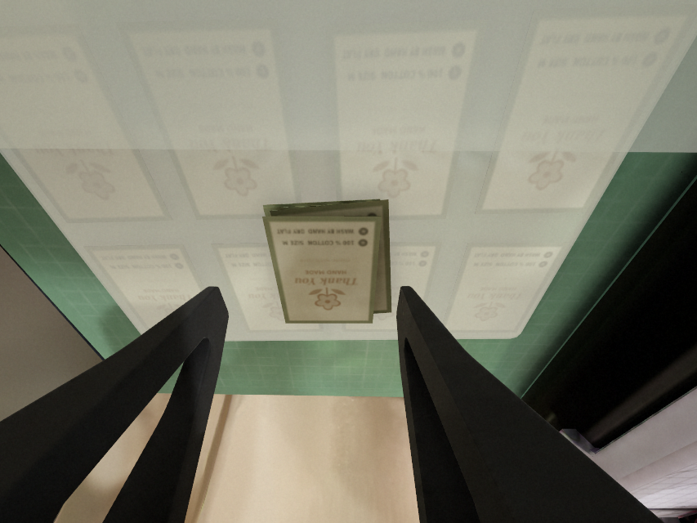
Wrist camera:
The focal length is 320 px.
the beige card located at (337,290) how wide
=> 44mm
